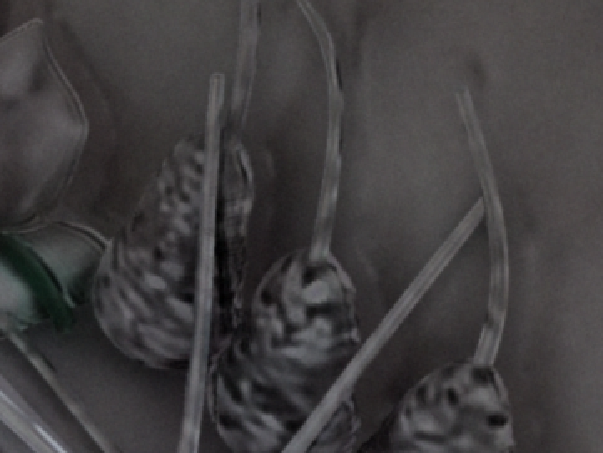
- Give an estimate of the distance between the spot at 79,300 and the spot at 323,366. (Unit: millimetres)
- 140 mm
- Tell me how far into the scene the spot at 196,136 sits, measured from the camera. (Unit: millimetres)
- 505 mm
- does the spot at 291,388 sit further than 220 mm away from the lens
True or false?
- true
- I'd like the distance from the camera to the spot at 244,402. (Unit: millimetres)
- 490 mm
